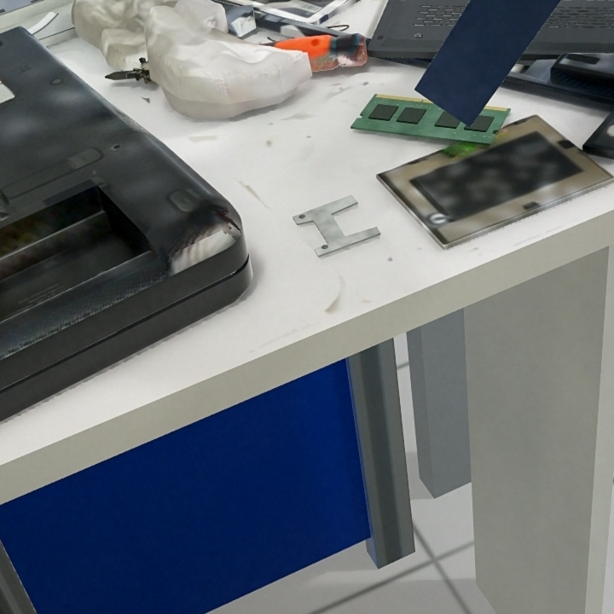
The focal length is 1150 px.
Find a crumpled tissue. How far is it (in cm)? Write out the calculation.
Location: (216, 66)
Edge pixels: (148, 66), (281, 49)
Size in the image = √((281 − 148)² + (66 − 49)²) = 134 px
Physical size ≈ 6.1 cm
Depth = focal length × physical size ÷ size in the image = 1150 × 6.1 ÷ 134 = 52.4 cm
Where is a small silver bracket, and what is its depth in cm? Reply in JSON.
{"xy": [329, 235], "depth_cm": 46.1}
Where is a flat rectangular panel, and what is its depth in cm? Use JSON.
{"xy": [454, 186], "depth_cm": 47.4}
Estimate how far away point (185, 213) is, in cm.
42.4
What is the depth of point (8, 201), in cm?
44.8
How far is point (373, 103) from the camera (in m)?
0.528
